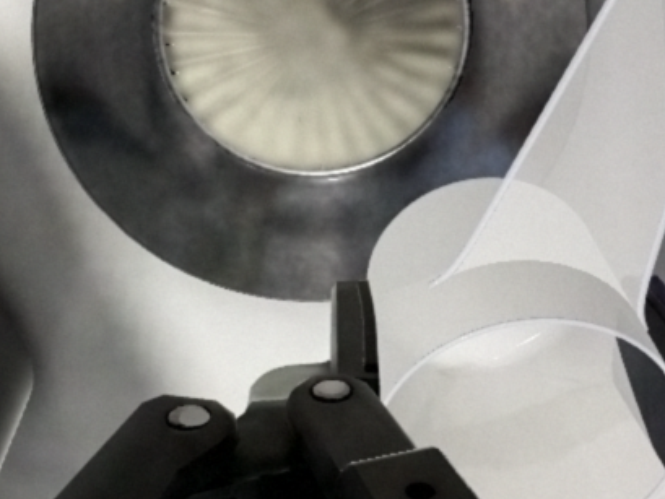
**Question:** what is distance of the small translucent cup seen at (566, 251) to the camera
Reply in plain English.
**Answer:** It's 14 cm away.

**Question:** Please tell me the depth of the spot at (43, 70) as seen from the camera. Reply in plain English.
**Answer:** Estimated at 22 cm.

**Question:** Check whether the distance from the camera to the spot at (311, 252) exceeds 50 cm.
**Answer:** No

